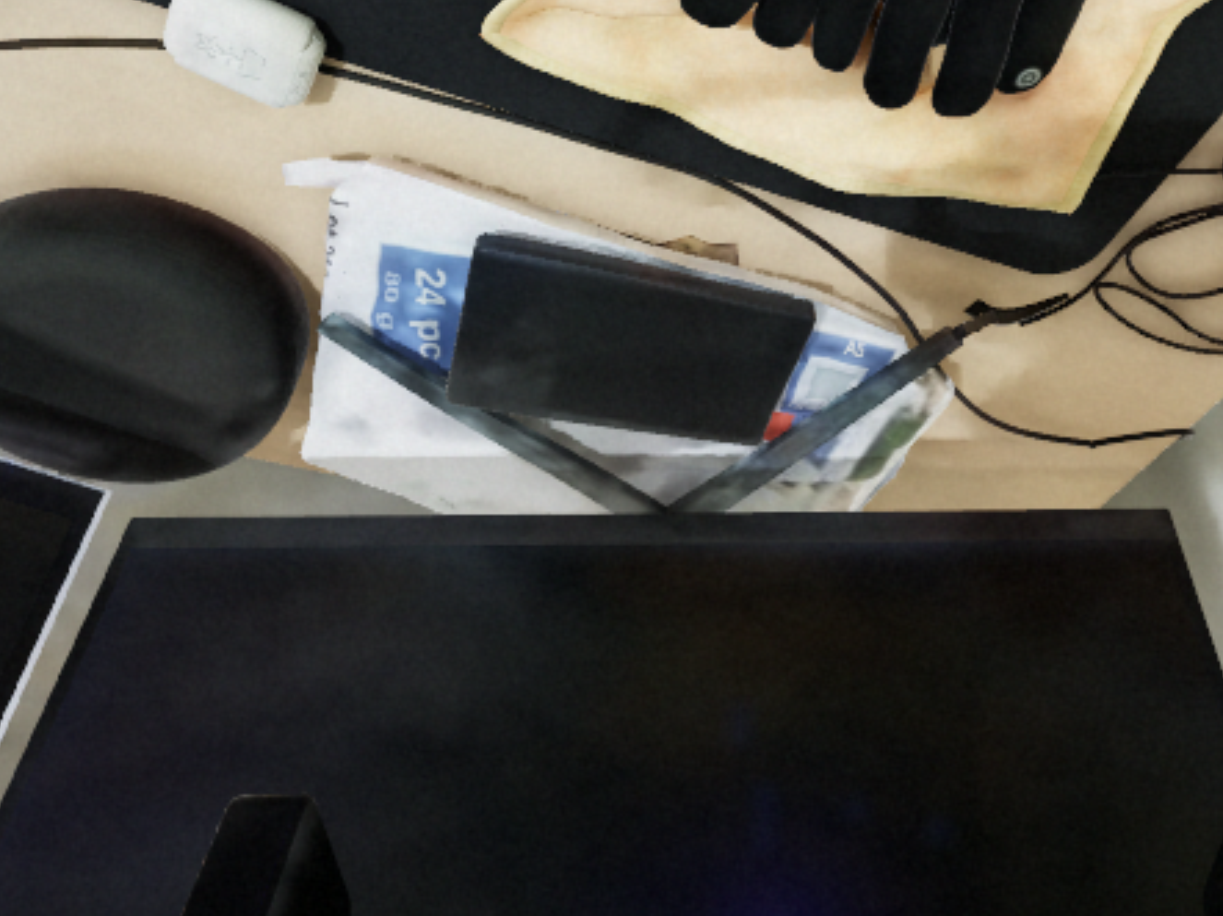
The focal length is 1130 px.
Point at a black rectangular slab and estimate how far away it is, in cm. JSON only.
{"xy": [701, 361], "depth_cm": 56.7}
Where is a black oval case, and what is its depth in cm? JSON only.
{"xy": [87, 355], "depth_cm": 55.8}
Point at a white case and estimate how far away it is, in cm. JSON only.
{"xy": [208, 42], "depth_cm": 45.9}
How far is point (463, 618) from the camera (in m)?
0.519
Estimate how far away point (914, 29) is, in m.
0.441
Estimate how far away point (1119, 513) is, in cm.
56.1
